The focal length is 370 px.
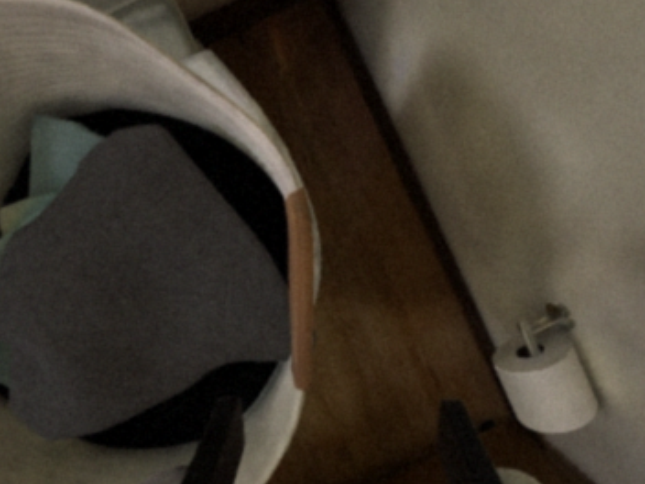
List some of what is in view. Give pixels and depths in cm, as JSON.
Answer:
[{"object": "white toilet paper roll", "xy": [528, 385], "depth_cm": 51.5}, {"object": "gray towel", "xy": [114, 340], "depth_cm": 29.1}]

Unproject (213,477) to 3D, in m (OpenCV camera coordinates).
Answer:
(-0.029, 0.062, 0.096)

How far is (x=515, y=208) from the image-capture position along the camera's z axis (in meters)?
0.54

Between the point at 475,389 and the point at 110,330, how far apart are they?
1033 mm

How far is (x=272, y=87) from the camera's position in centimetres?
102.6

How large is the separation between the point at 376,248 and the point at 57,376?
0.84 meters

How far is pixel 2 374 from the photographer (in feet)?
1.25

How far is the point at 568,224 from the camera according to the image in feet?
1.45

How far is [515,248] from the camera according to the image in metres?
0.60

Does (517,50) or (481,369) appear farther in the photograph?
(481,369)

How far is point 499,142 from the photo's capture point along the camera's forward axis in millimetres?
508

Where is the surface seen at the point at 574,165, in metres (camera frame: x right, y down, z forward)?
(0.275, -0.082, 0.391)

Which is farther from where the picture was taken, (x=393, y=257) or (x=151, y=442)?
(x=393, y=257)

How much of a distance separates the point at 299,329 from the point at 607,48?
0.34m

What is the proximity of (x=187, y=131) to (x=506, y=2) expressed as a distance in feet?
1.19

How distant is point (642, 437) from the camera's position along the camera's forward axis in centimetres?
48.7

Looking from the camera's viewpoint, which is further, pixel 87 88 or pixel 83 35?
pixel 87 88

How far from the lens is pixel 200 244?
0.30m
